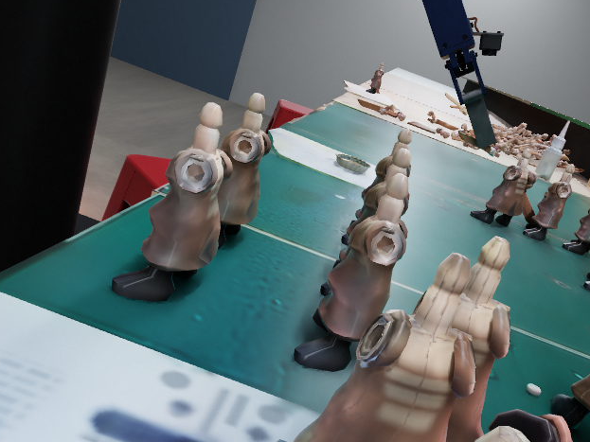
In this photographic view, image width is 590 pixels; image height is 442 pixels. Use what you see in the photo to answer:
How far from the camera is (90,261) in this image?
0.200 metres

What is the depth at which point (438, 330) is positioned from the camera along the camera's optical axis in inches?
4.25

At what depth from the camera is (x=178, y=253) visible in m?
0.184

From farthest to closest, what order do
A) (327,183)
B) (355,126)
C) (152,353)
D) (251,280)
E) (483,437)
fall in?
1. (355,126)
2. (327,183)
3. (251,280)
4. (152,353)
5. (483,437)

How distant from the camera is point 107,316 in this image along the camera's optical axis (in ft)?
0.566

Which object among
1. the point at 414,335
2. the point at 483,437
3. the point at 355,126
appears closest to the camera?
the point at 483,437

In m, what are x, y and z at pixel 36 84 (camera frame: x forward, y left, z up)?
(0.749, 0.307, 0.161)

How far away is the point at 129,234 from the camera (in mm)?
230

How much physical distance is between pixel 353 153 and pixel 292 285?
0.328 m

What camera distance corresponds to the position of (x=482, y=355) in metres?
0.132

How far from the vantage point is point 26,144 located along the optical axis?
2.530 ft

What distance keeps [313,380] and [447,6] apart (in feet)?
1.968

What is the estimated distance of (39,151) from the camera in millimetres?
780

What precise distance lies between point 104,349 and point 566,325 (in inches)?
9.20

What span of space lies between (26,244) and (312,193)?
0.583m

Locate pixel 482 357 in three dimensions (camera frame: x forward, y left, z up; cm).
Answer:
(13.2, -4.2, -3.1)

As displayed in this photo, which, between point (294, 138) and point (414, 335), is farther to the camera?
point (294, 138)

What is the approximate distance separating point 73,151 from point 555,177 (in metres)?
0.710

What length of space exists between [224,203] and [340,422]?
5.39 inches

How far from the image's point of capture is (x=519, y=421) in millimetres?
116

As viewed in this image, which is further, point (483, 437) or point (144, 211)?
point (144, 211)

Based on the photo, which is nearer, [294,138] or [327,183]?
[327,183]

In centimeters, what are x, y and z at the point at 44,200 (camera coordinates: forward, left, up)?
(81.0, 32.6, 2.6)
